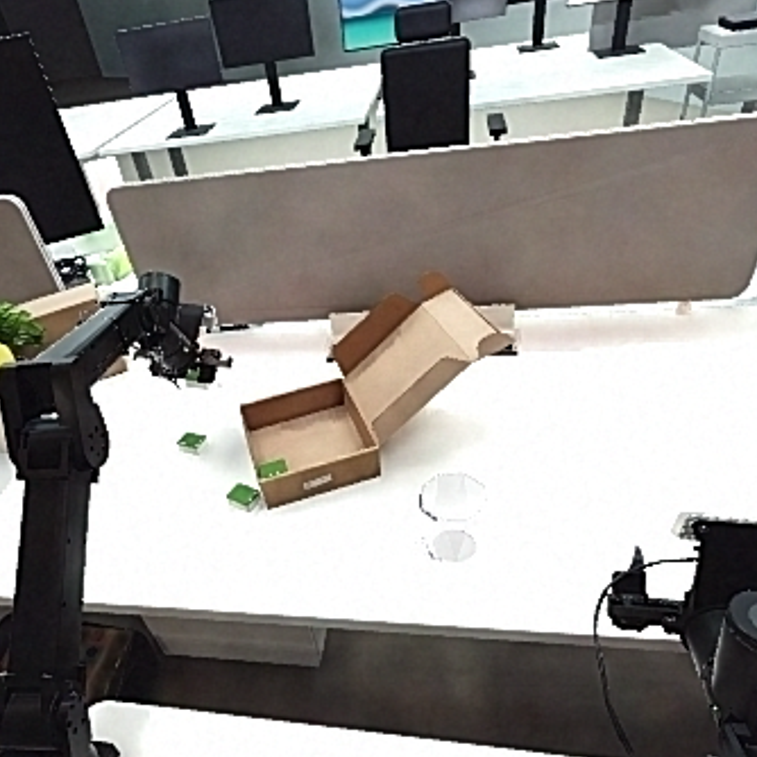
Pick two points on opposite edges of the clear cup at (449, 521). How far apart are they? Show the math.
Real span ≈ 11.3 cm
Opposite edges: (443, 561), (458, 474)
Span in the image = √((458 - 443)² + (561 - 474)²) = 88 px
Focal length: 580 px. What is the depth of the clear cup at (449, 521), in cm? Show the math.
Depth = focal length · real span / span in the image = 580 · 11.3 / 88 = 74.5 cm
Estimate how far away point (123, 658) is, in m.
1.41
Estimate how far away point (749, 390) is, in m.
0.92
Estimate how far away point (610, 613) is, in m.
0.54
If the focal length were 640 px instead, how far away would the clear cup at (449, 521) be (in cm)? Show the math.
Depth = focal length · real span / span in the image = 640 · 11.3 / 88 = 82.2 cm
